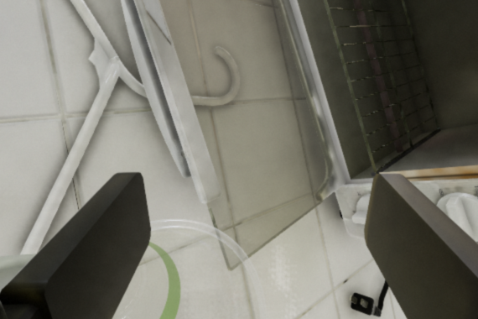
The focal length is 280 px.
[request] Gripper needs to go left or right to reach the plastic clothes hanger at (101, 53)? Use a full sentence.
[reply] Compared with the jaws, the plastic clothes hanger at (101, 53) is off to the left.
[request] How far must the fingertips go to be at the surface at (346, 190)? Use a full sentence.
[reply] The separation between the fingertips and the surface at (346, 190) measures 24 centimetres.
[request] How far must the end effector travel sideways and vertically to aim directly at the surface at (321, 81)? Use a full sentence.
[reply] To line the gripper up with the surface at (321, 81), it should move 7 centimetres to the right and 0 centimetres up.
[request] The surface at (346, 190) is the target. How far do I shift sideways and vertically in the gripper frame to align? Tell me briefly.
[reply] Move 10 centimetres to the right and 11 centimetres down.
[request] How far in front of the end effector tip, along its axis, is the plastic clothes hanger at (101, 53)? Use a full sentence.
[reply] Ignoring sideways offset, the plastic clothes hanger at (101, 53) is ahead of the fingertips along the gripper's axis by 14 centimetres.
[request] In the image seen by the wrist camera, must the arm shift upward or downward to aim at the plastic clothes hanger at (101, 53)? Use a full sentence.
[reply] From the wrist cam's viewpoint, getting the tool on the plastic clothes hanger at (101, 53) means going up.
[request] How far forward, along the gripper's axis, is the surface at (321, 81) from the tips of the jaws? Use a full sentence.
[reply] In the pointing direction, the distance still to close between the jaws and the surface at (321, 81) is 23 centimetres.
